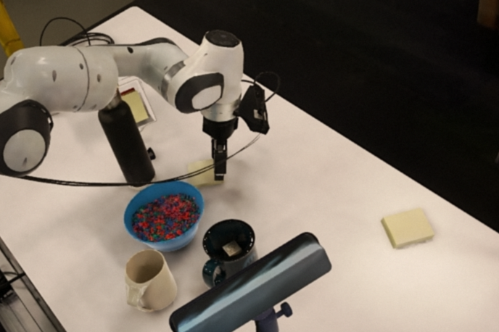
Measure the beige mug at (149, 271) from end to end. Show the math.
Real span ≈ 12.4 cm
Edge pixels: (147, 249), (153, 310)
Span in pixels = √((153 - 147)² + (310 - 249)²) = 61 px
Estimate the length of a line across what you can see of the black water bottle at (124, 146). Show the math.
Real span ≈ 7.3 cm
Edge pixels: (112, 151), (142, 139)
Span in pixels = √((142 - 112)² + (151 - 139)²) = 32 px
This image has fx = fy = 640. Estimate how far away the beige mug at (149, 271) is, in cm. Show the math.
Distance = focal length × real span / span in pixels = 640 × 12.4 / 61 = 130.1 cm
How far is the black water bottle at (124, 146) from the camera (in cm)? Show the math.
Distance = focal length × real span / span in pixels = 640 × 7.3 / 32 = 146.0 cm
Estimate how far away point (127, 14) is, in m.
2.072
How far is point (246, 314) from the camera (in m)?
0.615
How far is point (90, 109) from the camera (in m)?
1.084
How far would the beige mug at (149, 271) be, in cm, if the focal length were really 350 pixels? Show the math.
Distance = focal length × real span / span in pixels = 350 × 12.4 / 61 = 71.1 cm
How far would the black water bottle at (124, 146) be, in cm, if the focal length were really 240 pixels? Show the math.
Distance = focal length × real span / span in pixels = 240 × 7.3 / 32 = 54.8 cm
